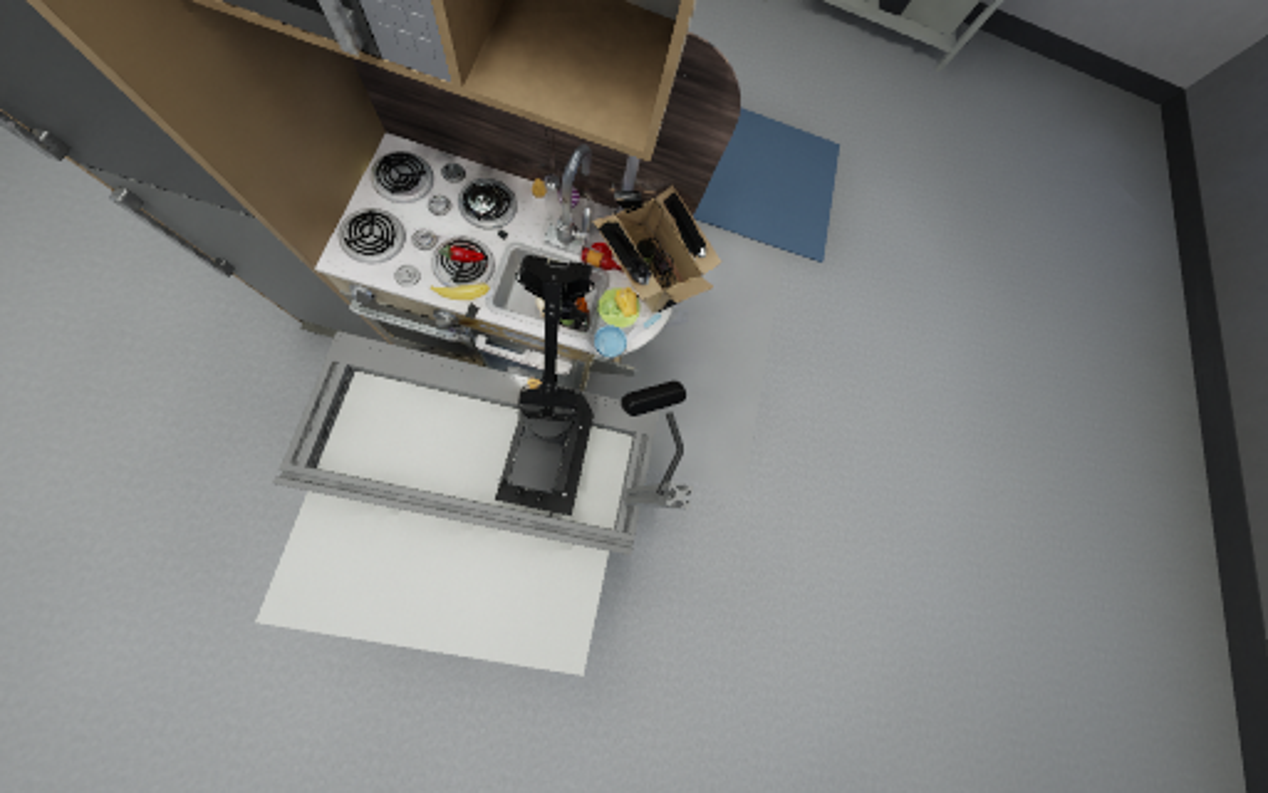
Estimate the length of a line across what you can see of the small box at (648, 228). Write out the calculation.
Physical size ≈ 24.9 cm
Edges: (625, 190), (682, 282)
Apparent size = √((682 - 625)² + (282 - 190)²) = 108 px
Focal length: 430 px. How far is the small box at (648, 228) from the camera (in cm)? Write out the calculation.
Distance = focal length · physical size / apparent size = 430 · 24.9 / 108 = 99.1 cm
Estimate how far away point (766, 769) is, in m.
1.357
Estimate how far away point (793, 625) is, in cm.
147.6
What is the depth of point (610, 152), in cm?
93.5
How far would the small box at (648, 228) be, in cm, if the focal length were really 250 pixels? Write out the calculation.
Distance = focal length · physical size / apparent size = 250 · 24.9 / 108 = 57.6 cm
